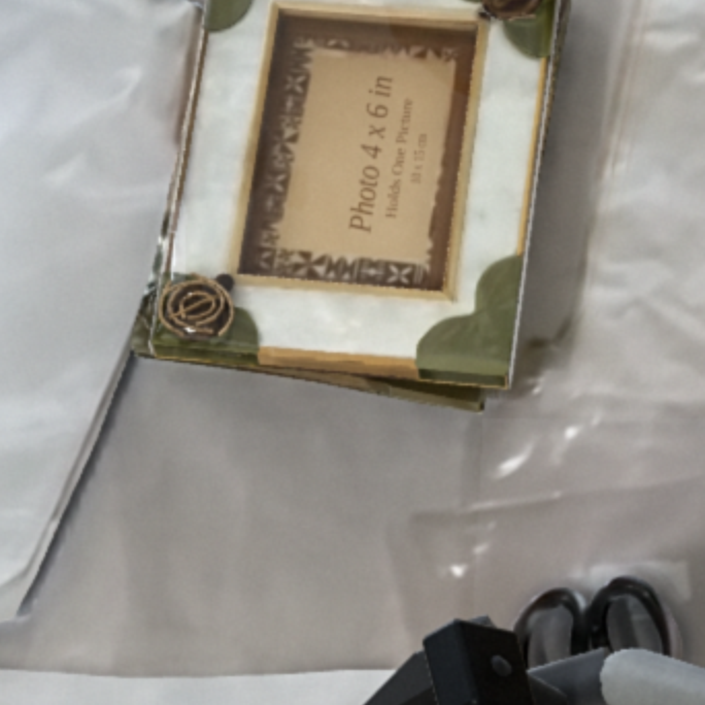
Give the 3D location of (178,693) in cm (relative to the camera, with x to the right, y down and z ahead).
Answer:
(-8.7, 17.0, 219.4)

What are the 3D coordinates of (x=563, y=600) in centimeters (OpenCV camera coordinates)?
(10.6, 12.4, 219.4)

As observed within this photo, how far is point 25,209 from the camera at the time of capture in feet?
7.44

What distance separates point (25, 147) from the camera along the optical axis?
228.1 cm

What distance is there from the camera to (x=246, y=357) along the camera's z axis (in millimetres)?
2177

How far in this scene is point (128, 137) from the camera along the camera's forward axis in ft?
7.55

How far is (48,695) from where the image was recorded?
86.64 inches

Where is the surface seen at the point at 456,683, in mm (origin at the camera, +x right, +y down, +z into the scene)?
(44, 139, 1848)

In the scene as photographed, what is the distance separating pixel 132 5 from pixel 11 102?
91 mm

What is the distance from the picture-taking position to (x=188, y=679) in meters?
2.20

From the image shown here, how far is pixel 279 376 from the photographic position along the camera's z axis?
221.0cm

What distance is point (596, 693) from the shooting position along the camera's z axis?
191.4 cm

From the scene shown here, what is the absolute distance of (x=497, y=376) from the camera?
2157mm
